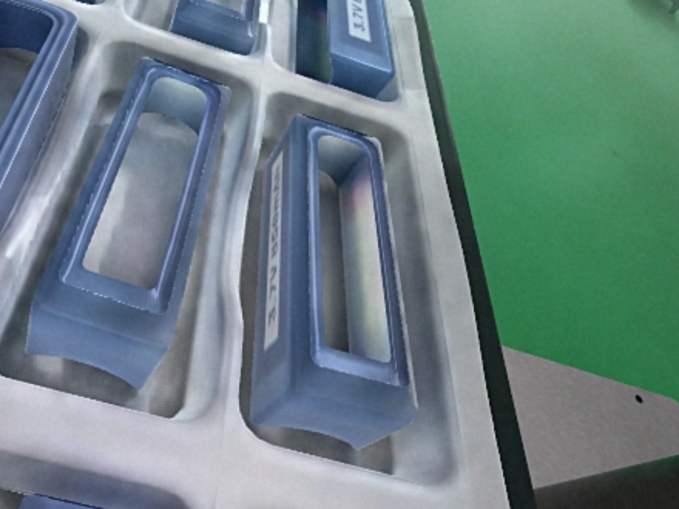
Operator: Pixel <343, 316> is how far from the camera? Tell me briefly.
Robot: Pixel <343, 316> has a depth from the camera of 0.149 meters.
Operator: For my depth test, please say which of pixel <648, 337> and pixel <141, 440> is the farther object. Tell me briefly.
Robot: Of pixel <648, 337> and pixel <141, 440>, the camera is farther from pixel <648, 337>.
Operator: Does pixel <91, 320> sit beyond the 0.2 meters mark from the camera?
Robot: no
Operator: Is pixel <448, 284> nearer the camera than pixel <414, 96>, or is it the reverse? Tell me briefly.
Robot: In the depth comparison of pixel <448, 284> and pixel <414, 96>, the closer one is pixel <448, 284>.
Operator: For this image, determine the depth of pixel <5, 458>. Tell me briefly.
Robot: The range from the camera to pixel <5, 458> is 0.078 meters.
